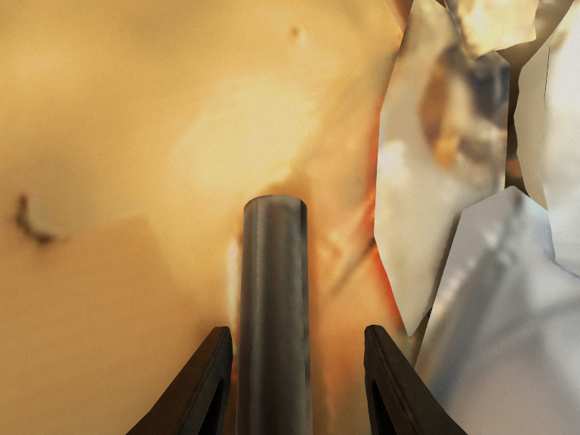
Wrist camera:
<question>Is the spot at pixel (x=456, y=7) nearer to the camera than the dark grey metal tube located at (x=272, y=349), or the other way round?</question>
<answer>the dark grey metal tube located at (x=272, y=349)</answer>
<question>What depth would a depth sensor at the camera report for the spot at pixel (x=241, y=309)?</question>
<answer>0.109 m</answer>
<question>Which has the larger depth value, the spot at pixel (x=520, y=198) or the spot at pixel (x=244, y=264)?</question>
<answer>the spot at pixel (x=520, y=198)</answer>
<question>Which one's nearer, the spot at pixel (x=225, y=154) or the spot at pixel (x=453, y=382)?</question>
<answer>the spot at pixel (x=453, y=382)</answer>
<question>what depth is the spot at pixel (x=484, y=369) at</question>
<answer>0.115 m</answer>
<question>The spot at pixel (x=520, y=198) and the dark grey metal tube located at (x=272, y=349): distance?</question>
<answer>0.128 m</answer>
